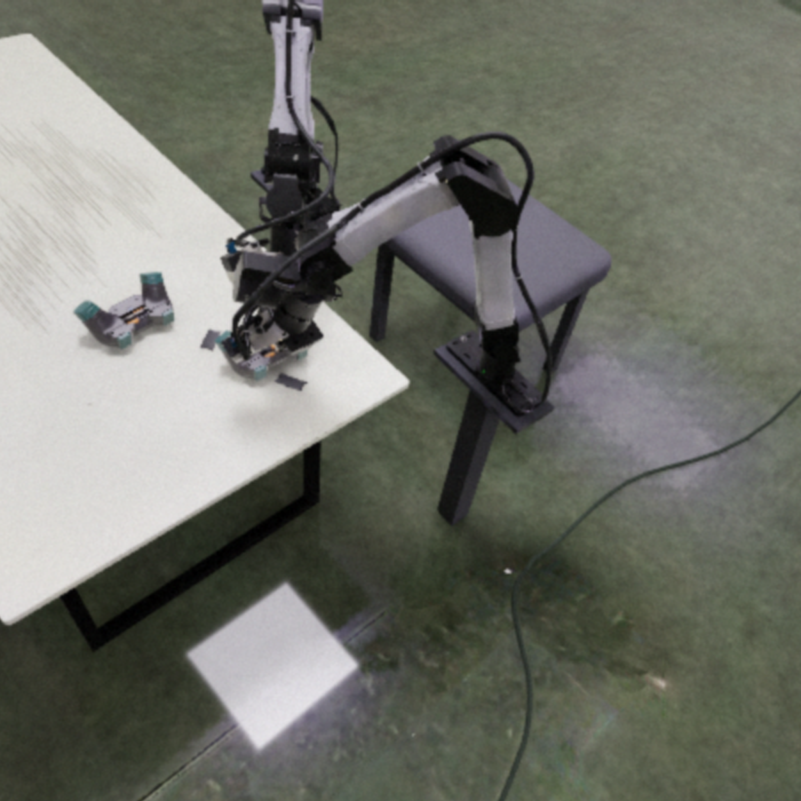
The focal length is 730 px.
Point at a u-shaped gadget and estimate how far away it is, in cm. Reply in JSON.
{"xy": [112, 329], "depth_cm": 120.9}
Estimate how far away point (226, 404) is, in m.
1.195
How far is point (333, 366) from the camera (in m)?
1.283
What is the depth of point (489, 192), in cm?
95.1
